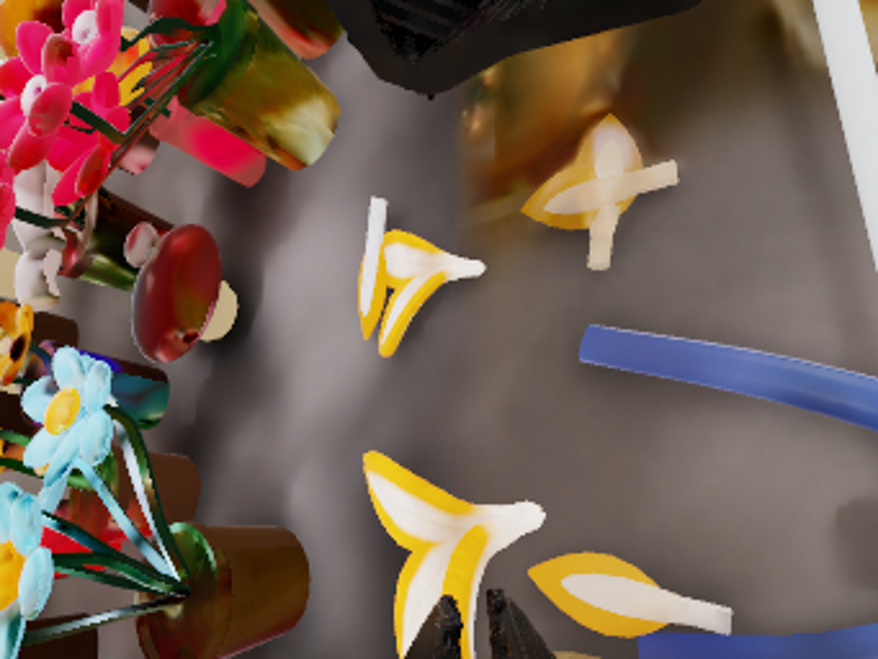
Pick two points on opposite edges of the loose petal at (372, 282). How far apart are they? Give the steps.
True size ≈ 5.2 cm
Opposite edges: (372, 198), (372, 332)
Apparent size = 332 − 198 = 134 px
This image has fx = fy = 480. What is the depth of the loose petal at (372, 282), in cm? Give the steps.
Distance from the camera = focal length × true size / apparent size = 480 × 5.2 / 134 = 18.6 cm
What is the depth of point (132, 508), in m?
0.221
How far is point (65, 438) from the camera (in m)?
0.138
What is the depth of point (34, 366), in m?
0.257
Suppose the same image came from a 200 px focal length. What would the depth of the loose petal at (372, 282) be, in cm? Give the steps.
Distance from the camera = focal length × true size / apparent size = 200 × 5.2 / 134 = 7.8 cm
